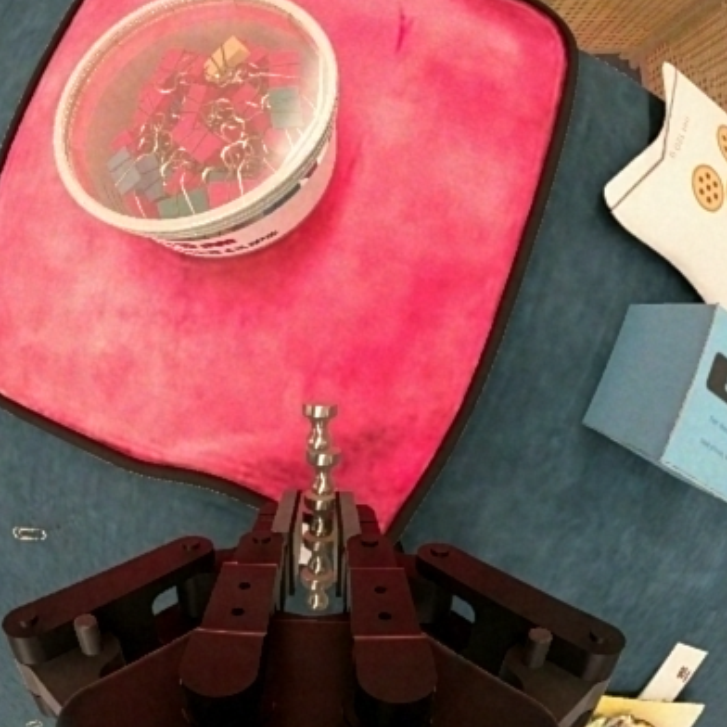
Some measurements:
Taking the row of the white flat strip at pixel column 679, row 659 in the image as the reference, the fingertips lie above it.
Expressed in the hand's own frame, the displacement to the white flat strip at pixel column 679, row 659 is 29 cm to the right, 18 cm down and 5 cm forward.
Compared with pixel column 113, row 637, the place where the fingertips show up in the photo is higher.
